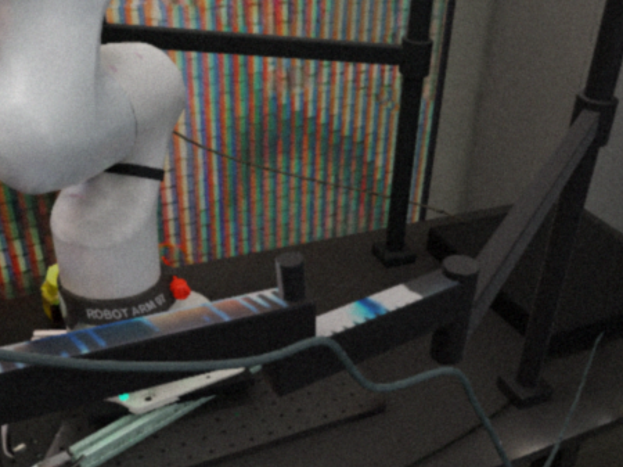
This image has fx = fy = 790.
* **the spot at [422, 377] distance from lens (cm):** 41.1
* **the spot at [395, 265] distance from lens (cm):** 136.6
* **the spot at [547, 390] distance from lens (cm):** 104.9
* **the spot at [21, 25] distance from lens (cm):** 78.2
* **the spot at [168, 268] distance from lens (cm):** 99.6
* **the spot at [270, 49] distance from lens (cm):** 120.6
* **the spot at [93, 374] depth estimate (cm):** 37.5
